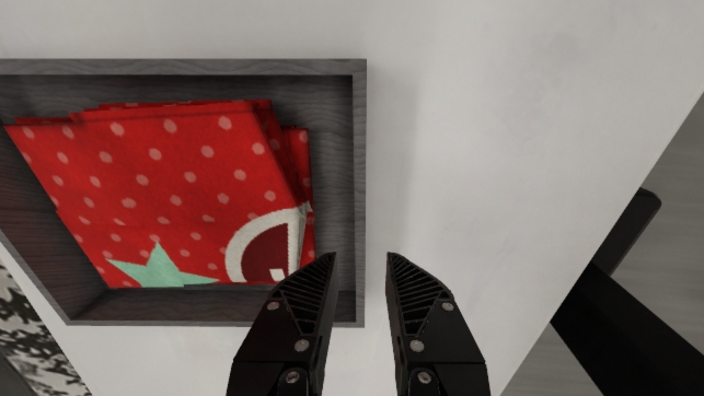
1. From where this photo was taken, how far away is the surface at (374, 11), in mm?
Around 172 millimeters
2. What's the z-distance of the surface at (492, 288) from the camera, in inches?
Around 10.6 inches
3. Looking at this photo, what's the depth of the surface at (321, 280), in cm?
Around 12.1 centimeters
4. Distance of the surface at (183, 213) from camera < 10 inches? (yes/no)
Yes
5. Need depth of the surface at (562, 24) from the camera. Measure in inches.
Around 6.6 inches
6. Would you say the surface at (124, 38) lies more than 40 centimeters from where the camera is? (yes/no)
No
